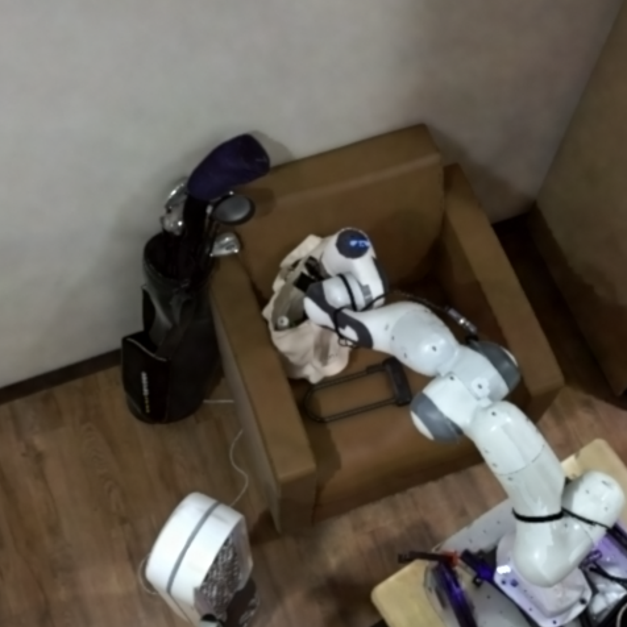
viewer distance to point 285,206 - 231 centimetres
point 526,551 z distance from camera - 166 centimetres
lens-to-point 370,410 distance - 246 centimetres
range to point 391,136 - 239 centimetres
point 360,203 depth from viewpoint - 236 centimetres
